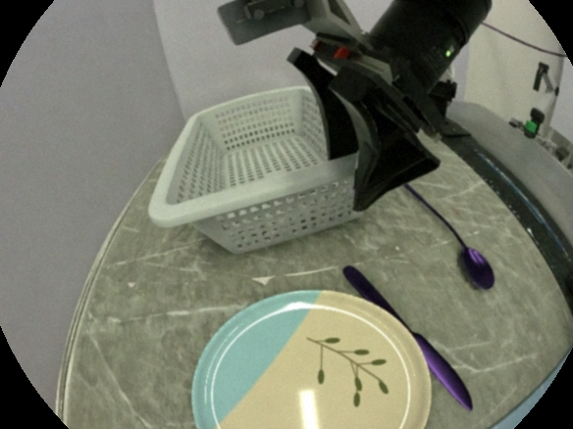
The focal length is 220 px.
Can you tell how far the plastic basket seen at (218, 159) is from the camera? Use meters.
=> The range from the camera to the plastic basket seen at (218, 159) is 0.40 m.
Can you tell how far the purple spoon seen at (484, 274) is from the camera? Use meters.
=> The range from the camera to the purple spoon seen at (484, 274) is 0.18 m.
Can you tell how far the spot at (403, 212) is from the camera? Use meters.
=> The range from the camera to the spot at (403, 212) is 0.27 m.
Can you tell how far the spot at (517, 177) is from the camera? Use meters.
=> The range from the camera to the spot at (517, 177) is 0.27 m.
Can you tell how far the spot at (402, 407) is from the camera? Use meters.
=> The range from the camera to the spot at (402, 407) is 0.11 m.
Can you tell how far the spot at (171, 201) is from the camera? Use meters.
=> The range from the camera to the spot at (171, 201) is 0.19 m.
